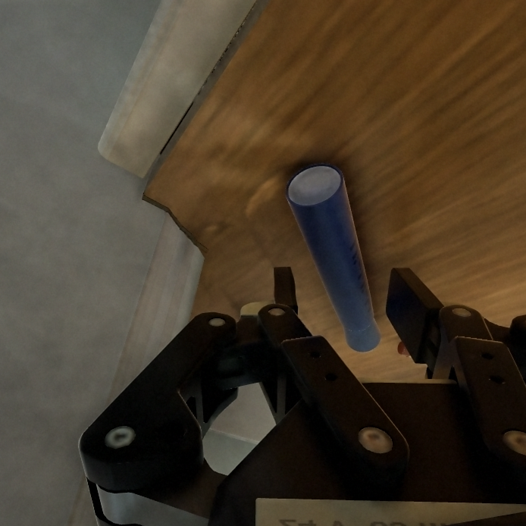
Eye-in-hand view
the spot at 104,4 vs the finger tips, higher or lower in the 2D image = higher
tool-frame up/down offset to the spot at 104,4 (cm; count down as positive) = -11
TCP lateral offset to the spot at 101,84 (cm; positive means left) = 10
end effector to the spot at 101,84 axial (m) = 0.03
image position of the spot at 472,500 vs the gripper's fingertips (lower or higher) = lower
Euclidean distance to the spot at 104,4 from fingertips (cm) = 17
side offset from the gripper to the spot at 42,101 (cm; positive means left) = 12
